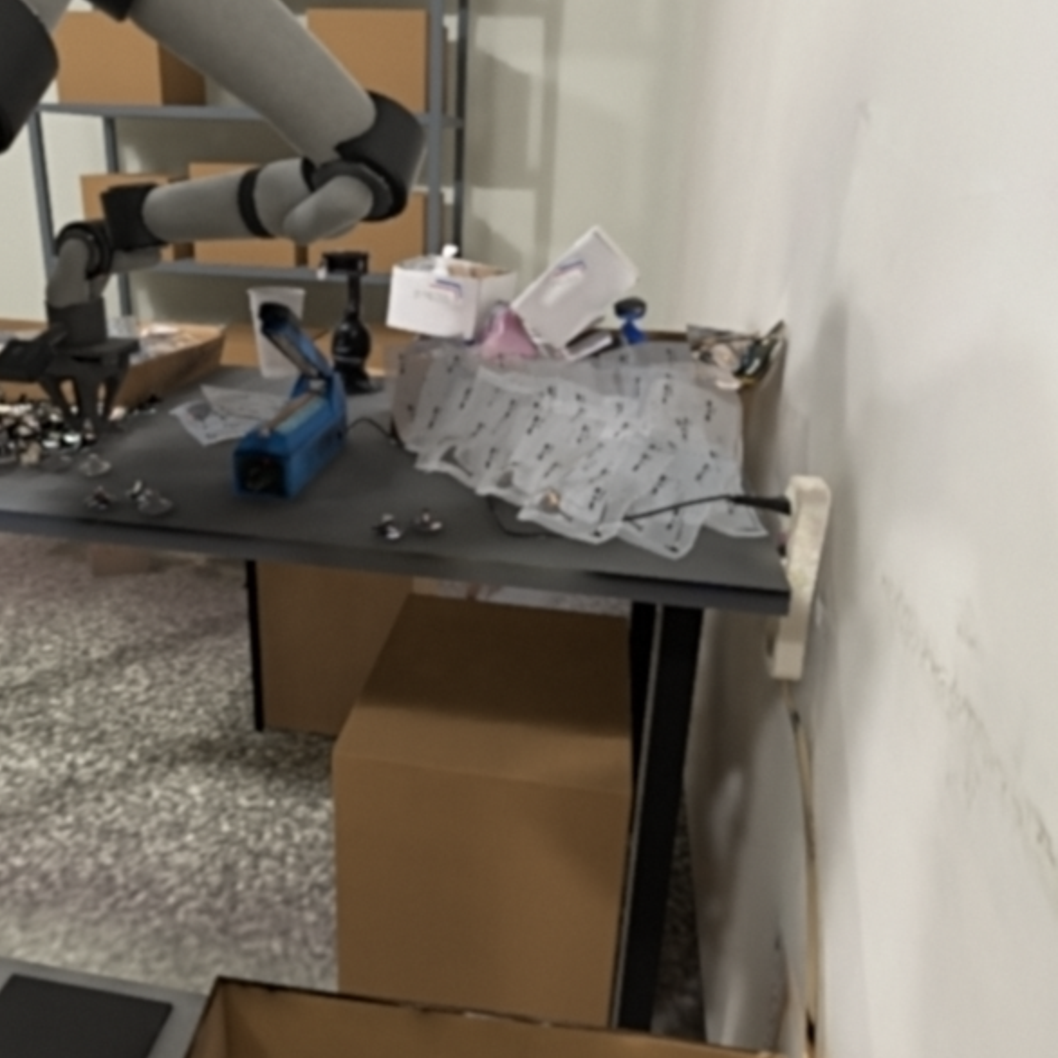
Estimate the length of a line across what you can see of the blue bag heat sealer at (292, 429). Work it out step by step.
Real span ≈ 17.9 cm
Edges: (281, 498), (308, 339)
Span in pixels = √((308 − 281)² + (498 − 339)²) = 161 px
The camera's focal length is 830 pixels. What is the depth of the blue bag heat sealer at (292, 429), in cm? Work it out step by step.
Distance from the camera = focal length × real span / span in pixels = 830 × 17.9 / 161 = 92.3 cm
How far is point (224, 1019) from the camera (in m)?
0.671
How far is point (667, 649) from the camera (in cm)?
82.1
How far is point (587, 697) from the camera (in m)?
1.092
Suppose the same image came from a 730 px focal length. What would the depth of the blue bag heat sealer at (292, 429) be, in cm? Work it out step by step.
Distance from the camera = focal length × real span / span in pixels = 730 × 17.9 / 161 = 81.2 cm
